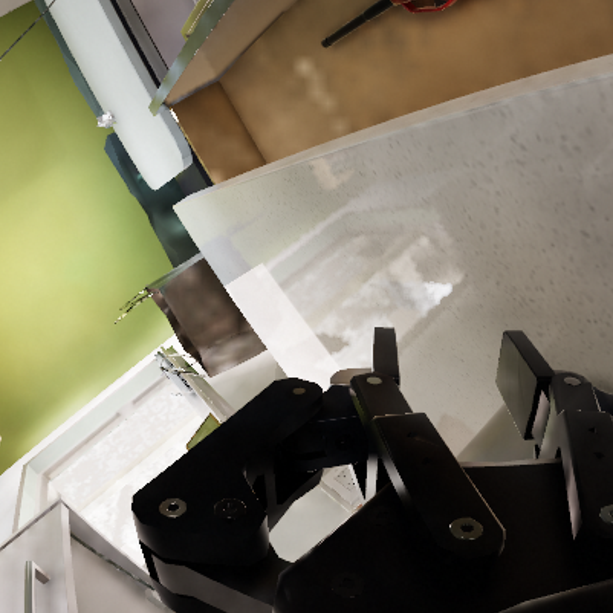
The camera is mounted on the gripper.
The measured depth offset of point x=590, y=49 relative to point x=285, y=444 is 15.7 centimetres.
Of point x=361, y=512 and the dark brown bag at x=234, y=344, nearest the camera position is point x=361, y=512.
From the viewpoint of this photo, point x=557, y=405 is 10.7 centimetres away.
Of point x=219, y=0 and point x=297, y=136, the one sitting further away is point x=297, y=136.
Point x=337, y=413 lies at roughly 11.8 centimetres from the camera.
